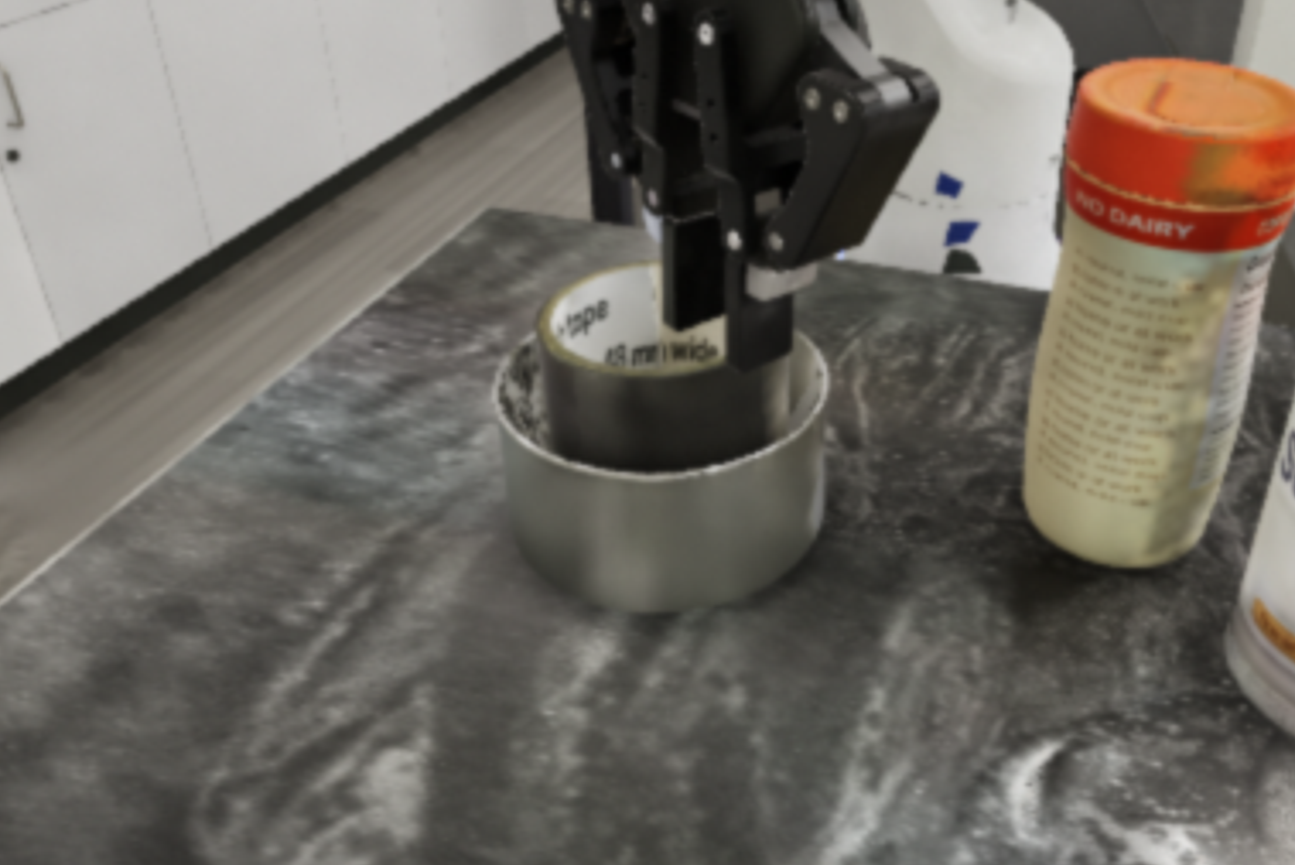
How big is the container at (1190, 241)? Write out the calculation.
Actual size ≈ 17.8 cm
Opposite edges: (1085, 559), (1209, 61)
Size in the image = √((1209 − 1085)² + (559 − 61)²) = 513 px
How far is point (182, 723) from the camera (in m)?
0.371
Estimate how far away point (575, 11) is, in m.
0.358
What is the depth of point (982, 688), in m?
0.391
